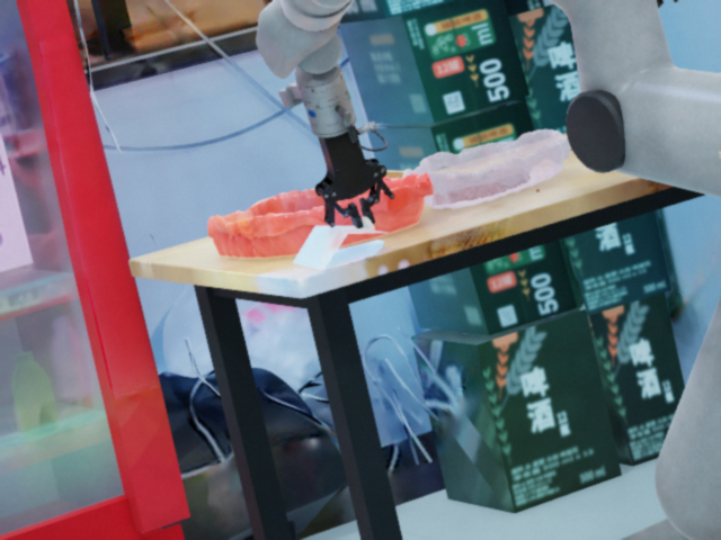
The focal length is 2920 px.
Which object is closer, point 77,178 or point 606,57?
point 606,57

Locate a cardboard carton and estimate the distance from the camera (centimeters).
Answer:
[436,46], 519.6 centimeters

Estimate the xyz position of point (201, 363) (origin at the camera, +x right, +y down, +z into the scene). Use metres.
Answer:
(-0.284, 0.167, 5.199)

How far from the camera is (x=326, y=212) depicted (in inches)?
144.53

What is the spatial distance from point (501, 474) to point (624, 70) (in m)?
1.795

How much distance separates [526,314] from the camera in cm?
529.6

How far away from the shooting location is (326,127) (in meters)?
3.592

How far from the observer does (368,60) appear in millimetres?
5354

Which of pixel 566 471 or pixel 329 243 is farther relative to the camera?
pixel 566 471

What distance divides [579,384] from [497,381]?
0.172 metres

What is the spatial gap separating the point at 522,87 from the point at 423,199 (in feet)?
4.895

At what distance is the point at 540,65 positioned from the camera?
17.370 feet

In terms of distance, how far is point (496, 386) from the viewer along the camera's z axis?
17.194 feet

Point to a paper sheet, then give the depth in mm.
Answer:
(319, 245), 3682 mm

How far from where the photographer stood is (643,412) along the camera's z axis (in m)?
5.411

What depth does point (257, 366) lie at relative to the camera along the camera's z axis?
17.166 ft

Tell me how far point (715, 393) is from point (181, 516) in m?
1.335

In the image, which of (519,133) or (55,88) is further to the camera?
(519,133)

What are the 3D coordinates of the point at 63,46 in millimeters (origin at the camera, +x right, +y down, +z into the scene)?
(-460, -347, 4529)
